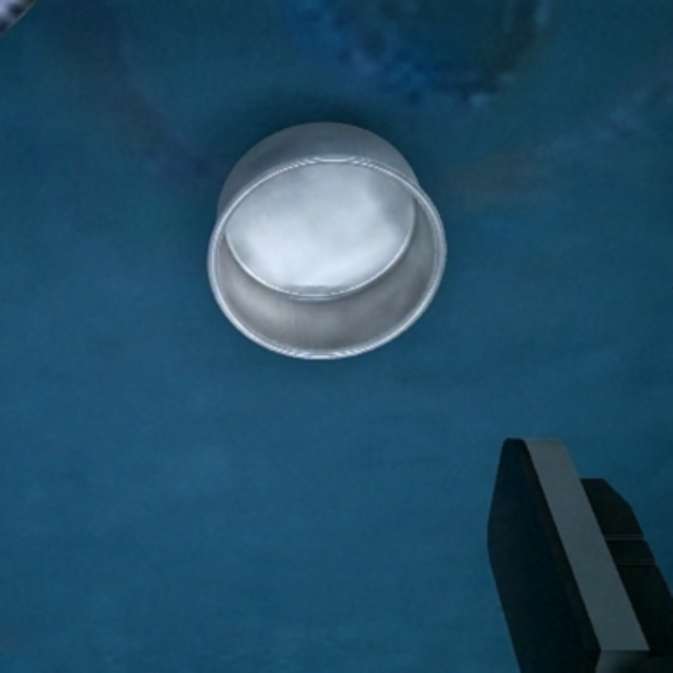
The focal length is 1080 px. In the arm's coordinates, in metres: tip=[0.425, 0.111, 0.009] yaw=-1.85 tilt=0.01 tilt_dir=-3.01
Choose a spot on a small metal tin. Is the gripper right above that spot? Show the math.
Small metal tin: at (335, 265)
Where the gripper would land: (215, 147)
Gap right in the picture ≈ 0.028 m
Gap up in the picture ≈ -0.030 m
Picture right, in the arm's axes = (cos(yaw), sin(yaw)) = (cos(-1.85), sin(-1.85)) = (-0.276, -0.961)
Picture up, in the arm's axes = (-sin(yaw), cos(yaw)) = (0.961, -0.276)
Move = gap right × picture right + gap up × picture up = 0.028 × (-0.276, -0.961) + (-0.030) × (0.961, -0.276) = (-0.037, -0.019) m
New position = tip + move = (0.425, 0.111) + (-0.037, -0.019) = (0.388, 0.092) m
Distance to move = √((-0.037)² + (-0.019)²) = 0.042 m
Lined up (within 0.02 m)? 0.042 ≥ 0.02, so no
